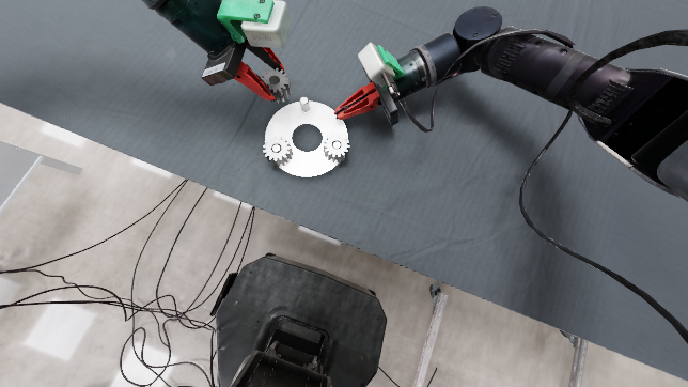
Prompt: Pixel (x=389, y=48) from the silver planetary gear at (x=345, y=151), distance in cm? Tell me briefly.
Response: They're about 24.6 cm apart.

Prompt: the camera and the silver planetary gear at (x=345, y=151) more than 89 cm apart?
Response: no

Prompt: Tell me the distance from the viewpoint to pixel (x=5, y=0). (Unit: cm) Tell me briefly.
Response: 44.8 cm from the camera.

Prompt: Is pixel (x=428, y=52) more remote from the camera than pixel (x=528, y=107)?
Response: no

